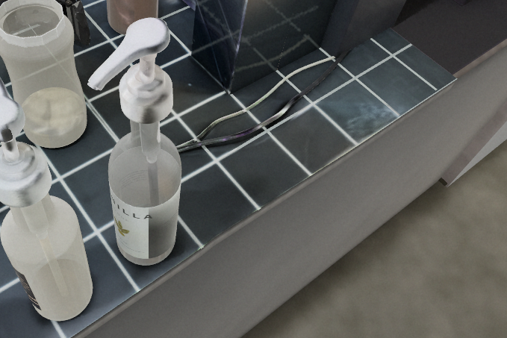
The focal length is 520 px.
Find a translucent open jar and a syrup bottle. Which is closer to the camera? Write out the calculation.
Translucent open jar: at (62, 111), depth: about 68.4 cm
Syrup bottle: at (54, 227), depth: about 46.4 cm
Compare the depths: 46.4 < 68.4
Closer to the camera: syrup bottle
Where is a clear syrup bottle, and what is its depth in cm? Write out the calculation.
Position in the image: (159, 170)
Endpoints: (110, 192), (179, 192)
Span in the image = 179 - 110 = 69 px
True span: about 7.1 cm
Depth = focal length * true span / span in the image = 520 * 7.1 / 69 = 53.5 cm
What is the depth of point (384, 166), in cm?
109.8
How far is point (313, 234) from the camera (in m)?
1.140
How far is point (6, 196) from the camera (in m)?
0.396
